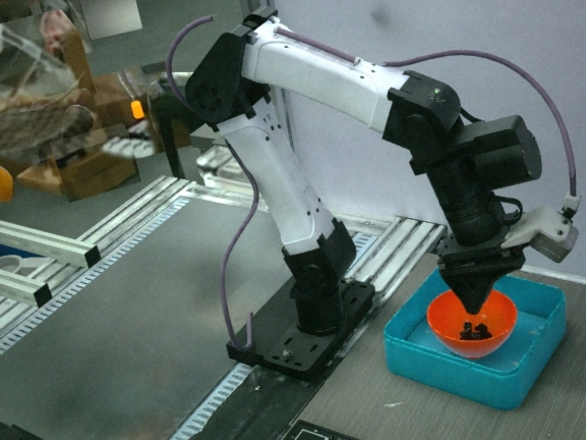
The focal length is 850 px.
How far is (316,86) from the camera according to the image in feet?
3.100

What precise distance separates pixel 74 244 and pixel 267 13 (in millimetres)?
649

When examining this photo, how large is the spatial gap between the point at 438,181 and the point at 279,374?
360 mm

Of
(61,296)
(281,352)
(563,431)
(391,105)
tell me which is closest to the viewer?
(391,105)

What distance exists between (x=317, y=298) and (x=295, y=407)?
0.141 metres

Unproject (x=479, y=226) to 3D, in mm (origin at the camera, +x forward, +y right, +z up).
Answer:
(951, 210, -7)

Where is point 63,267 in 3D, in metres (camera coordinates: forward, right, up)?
(1.459, -0.391, -0.081)

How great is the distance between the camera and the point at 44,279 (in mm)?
1425

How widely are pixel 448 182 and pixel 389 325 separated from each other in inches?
9.74

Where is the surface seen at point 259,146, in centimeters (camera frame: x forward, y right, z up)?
(102.5, -4.0, 8.9)

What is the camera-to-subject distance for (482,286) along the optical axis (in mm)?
1002

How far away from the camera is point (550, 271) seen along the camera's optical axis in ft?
4.252

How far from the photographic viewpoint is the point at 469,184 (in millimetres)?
935

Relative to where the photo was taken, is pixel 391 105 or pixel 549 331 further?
pixel 549 331

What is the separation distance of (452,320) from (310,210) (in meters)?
0.251

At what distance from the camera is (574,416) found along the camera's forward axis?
99.5 cm

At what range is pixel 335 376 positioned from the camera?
1.117 m

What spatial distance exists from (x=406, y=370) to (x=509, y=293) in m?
0.193

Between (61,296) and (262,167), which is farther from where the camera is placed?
(61,296)

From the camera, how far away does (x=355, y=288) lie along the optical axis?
122.4 cm

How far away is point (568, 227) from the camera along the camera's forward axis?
0.917 metres

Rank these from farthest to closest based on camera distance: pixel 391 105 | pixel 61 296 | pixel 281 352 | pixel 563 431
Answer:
pixel 61 296, pixel 281 352, pixel 563 431, pixel 391 105

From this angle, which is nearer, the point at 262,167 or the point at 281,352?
the point at 262,167
